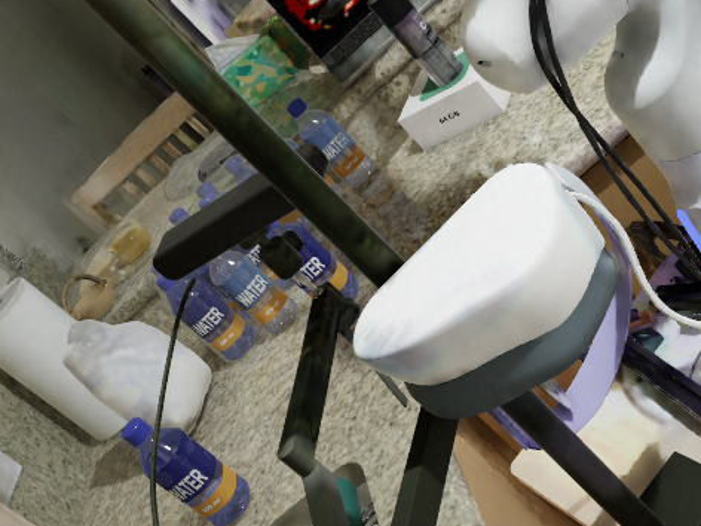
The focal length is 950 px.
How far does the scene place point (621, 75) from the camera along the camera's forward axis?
877 mm

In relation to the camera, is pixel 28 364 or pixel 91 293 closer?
pixel 28 364

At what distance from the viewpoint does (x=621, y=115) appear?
0.89m

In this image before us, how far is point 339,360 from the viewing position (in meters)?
1.26

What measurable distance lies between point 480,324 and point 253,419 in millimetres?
776

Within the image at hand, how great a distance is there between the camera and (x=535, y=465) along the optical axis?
3.436 ft

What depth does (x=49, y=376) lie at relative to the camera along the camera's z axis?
154.5 centimetres

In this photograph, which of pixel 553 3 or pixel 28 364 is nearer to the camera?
pixel 553 3

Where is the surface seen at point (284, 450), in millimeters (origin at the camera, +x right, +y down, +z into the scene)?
(-45, 128, 645)

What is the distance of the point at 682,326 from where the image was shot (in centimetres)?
100.6

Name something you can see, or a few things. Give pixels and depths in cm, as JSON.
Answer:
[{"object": "wooden chair", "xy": [140, 140], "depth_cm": 205.7}]

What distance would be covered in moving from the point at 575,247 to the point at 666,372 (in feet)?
1.33

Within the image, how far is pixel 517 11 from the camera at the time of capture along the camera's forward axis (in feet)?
2.60

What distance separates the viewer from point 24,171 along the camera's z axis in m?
2.43

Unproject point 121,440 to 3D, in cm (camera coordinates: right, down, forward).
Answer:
(-38.5, 29.7, 158.8)

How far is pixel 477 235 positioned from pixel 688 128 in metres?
0.34

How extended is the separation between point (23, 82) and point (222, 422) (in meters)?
1.92
